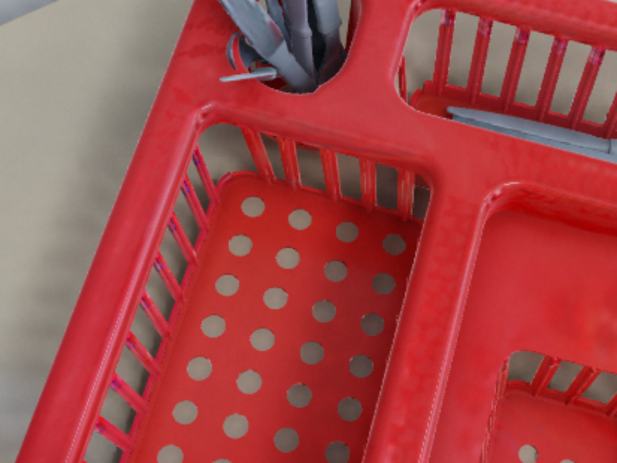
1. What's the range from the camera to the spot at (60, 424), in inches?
13.7 inches
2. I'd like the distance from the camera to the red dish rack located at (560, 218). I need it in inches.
15.6 inches
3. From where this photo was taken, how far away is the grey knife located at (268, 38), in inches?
16.1 inches
